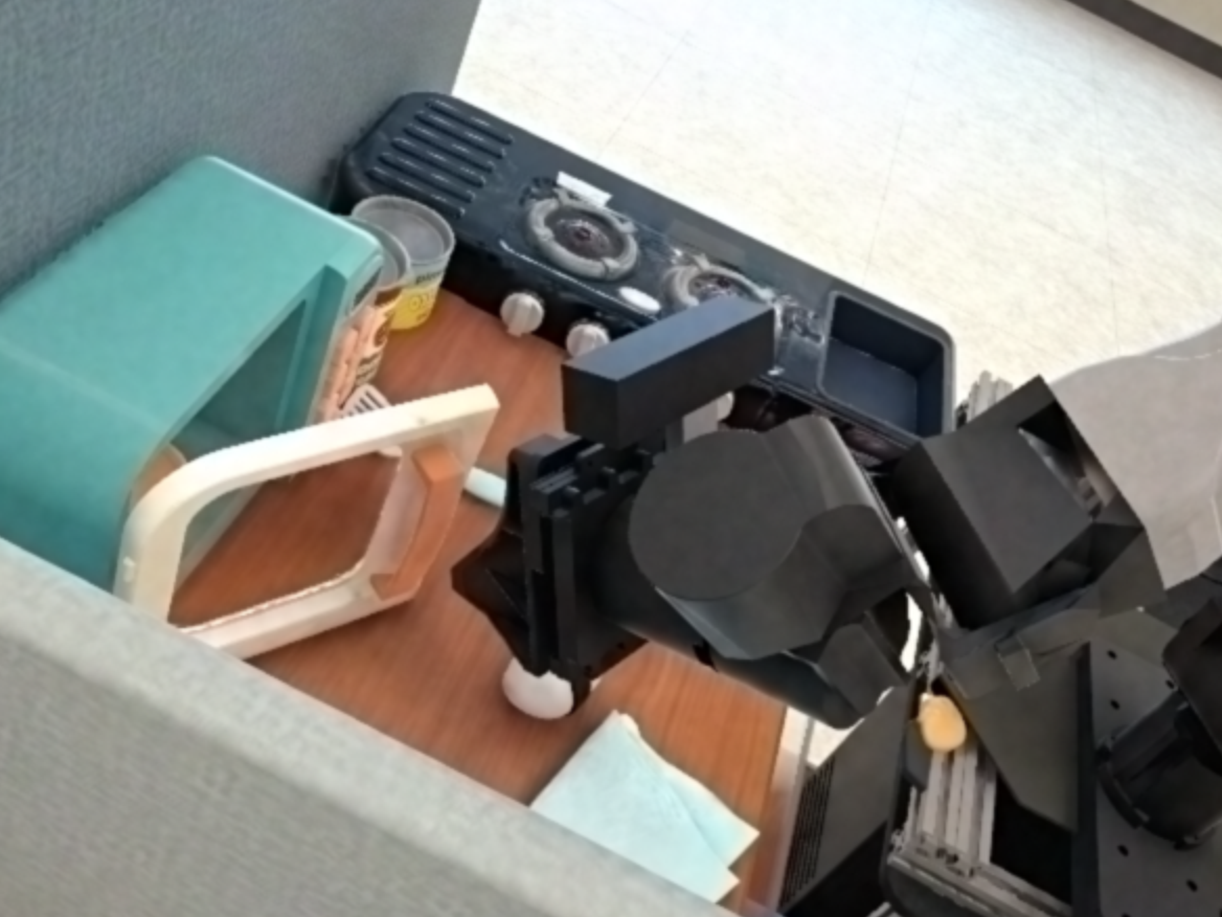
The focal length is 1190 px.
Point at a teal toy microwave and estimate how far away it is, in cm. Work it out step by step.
Pixel: (109, 371)
Edge pixels: (4, 293), (449, 521)
Size in the image = √((449 - 4)² + (521 - 293)²) = 500 px
True size ≈ 20.2 cm
Depth = focal length × true size / size in the image = 1190 × 20.2 / 500 = 48.1 cm
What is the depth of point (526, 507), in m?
0.450
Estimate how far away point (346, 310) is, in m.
0.571
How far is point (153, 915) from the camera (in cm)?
39.7
